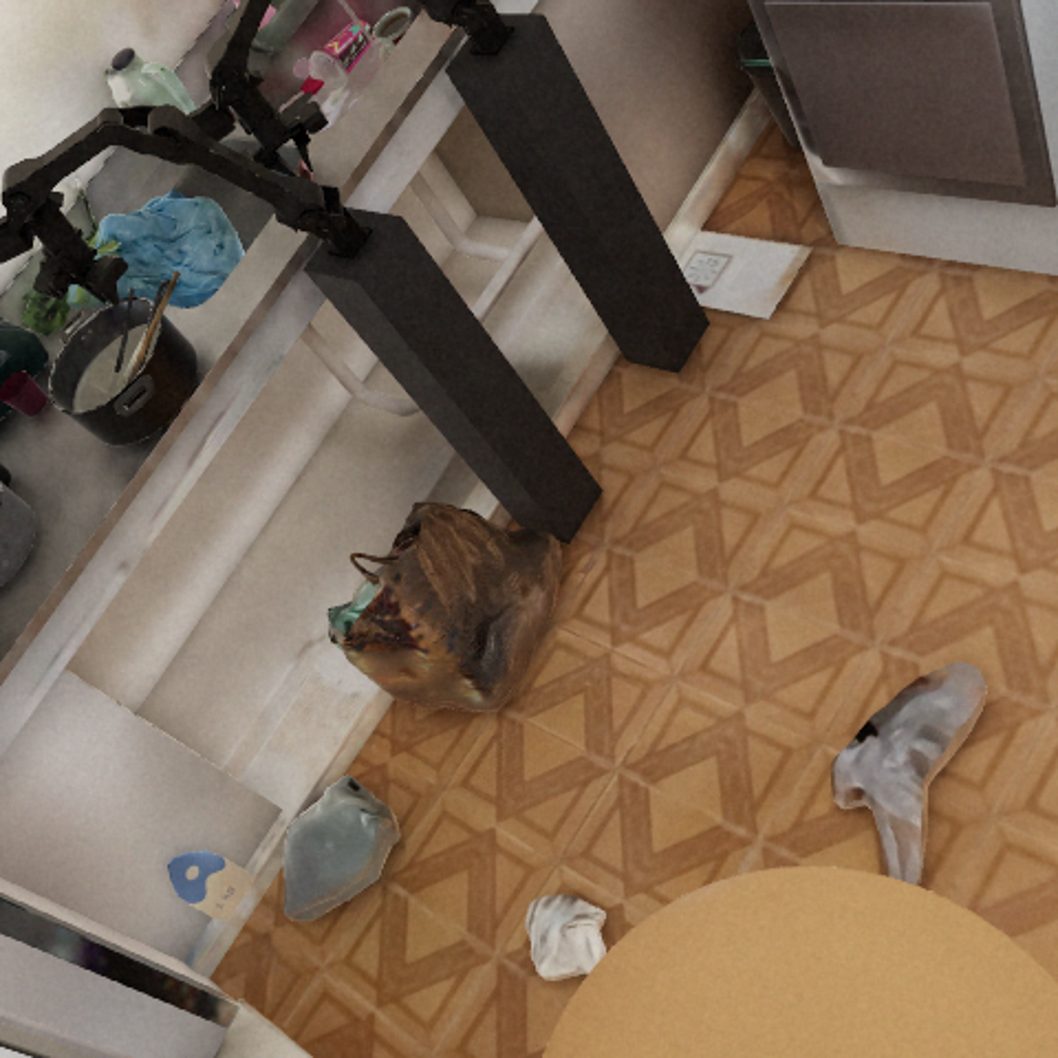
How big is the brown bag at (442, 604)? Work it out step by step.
True span ≈ 41.9 cm
Edge pixels: (403, 702), (480, 513)
Span in the image = sqrt((480 - 403)^2 + (702 - 513)^2) = 204 px
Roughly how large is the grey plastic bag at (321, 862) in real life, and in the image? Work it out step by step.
True span ≈ 26.3 cm
Edge pixels: (284, 897), (384, 804)
Span in the image = sqrt((384 - 284)^2 + (897 - 804)^2) = 137 px
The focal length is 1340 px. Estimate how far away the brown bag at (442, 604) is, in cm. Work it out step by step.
Depth = focal length * true span / span in the image = 1340 * 41.9 / 204 = 275.2 cm
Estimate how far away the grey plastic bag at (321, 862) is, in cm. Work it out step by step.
Depth = focal length * true span / span in the image = 1340 * 26.3 / 137 = 257.2 cm
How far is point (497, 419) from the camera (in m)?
2.546
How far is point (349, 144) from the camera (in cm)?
242.9
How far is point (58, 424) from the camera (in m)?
2.436
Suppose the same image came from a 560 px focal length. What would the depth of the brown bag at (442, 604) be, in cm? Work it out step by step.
Depth = focal length * true span / span in the image = 560 * 41.9 / 204 = 115.0 cm
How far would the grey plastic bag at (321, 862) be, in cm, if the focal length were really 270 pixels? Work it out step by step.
Depth = focal length * true span / span in the image = 270 * 26.3 / 137 = 51.8 cm
